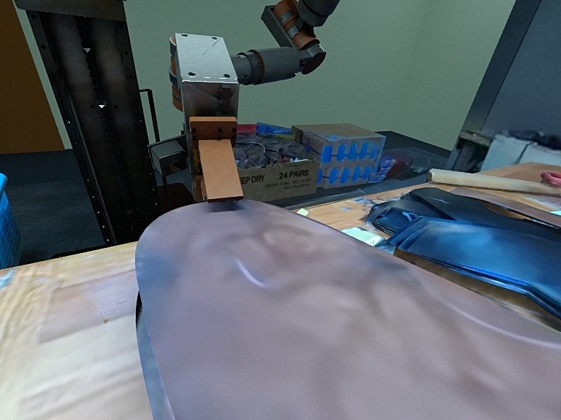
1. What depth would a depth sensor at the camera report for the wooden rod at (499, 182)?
~447 mm
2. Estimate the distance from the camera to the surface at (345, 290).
~145 mm
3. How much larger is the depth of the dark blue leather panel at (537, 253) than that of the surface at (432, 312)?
~97 mm
